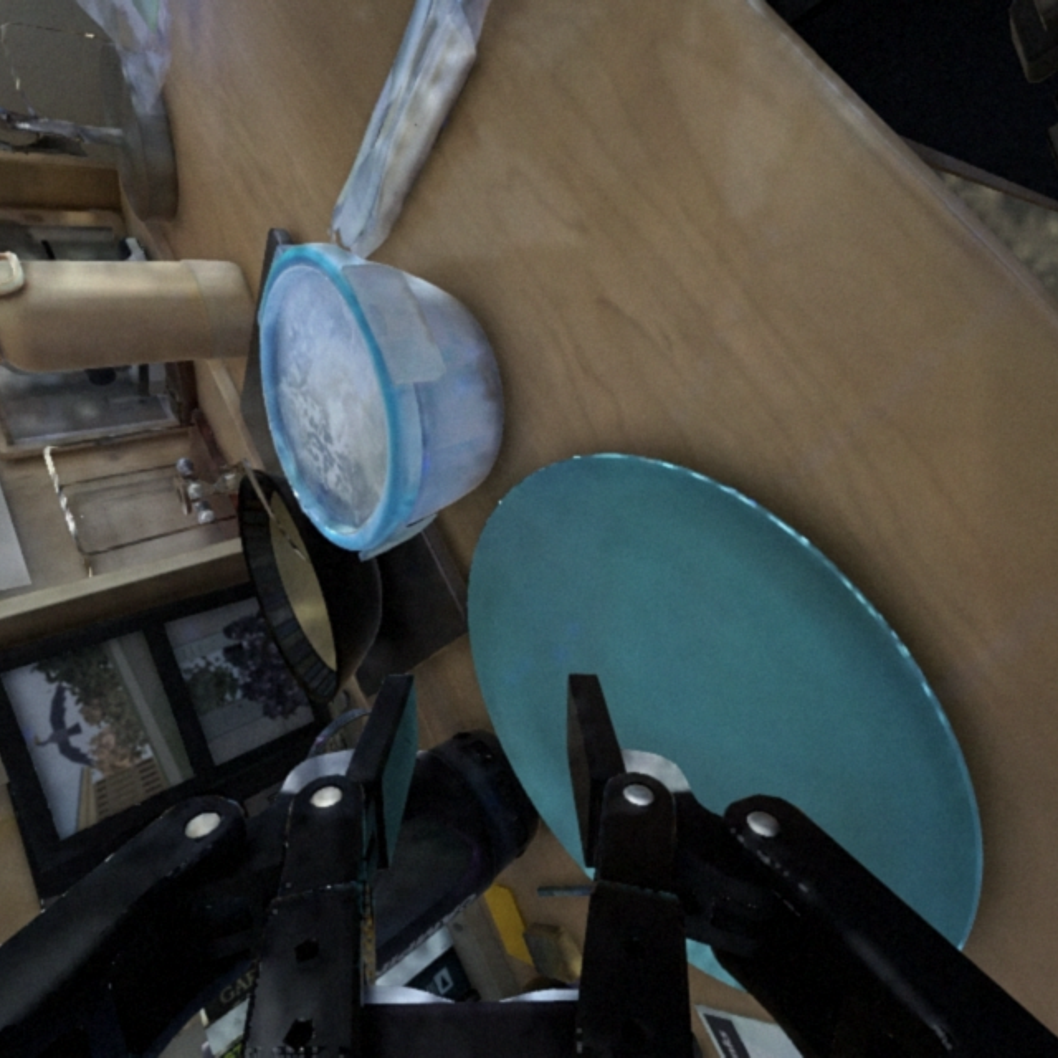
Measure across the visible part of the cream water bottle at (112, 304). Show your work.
Actual size ≈ 9.2 cm
Edges: (112, 261), (113, 366)
Size in pixels = sqrt((113 - 112)^2 + (366 - 261)^2) = 105 px
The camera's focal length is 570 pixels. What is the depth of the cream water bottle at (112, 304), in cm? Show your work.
Distance = focal length * actual size / size in pixels = 570 * 9.2 / 105 = 49.9 cm
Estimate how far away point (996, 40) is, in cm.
65.6
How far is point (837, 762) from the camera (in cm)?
21.7
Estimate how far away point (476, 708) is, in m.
0.44
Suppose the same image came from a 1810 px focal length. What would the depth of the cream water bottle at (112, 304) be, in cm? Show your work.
Distance = focal length * actual size / size in pixels = 1810 * 9.2 / 105 = 158.6 cm
